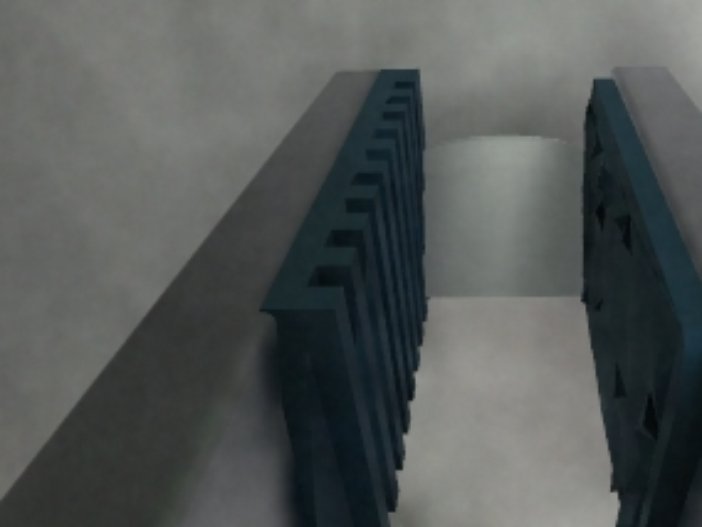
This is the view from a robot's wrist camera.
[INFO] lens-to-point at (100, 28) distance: 4.3 in
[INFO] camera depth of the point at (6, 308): 5.4 in
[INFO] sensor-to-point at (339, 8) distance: 3.8 in
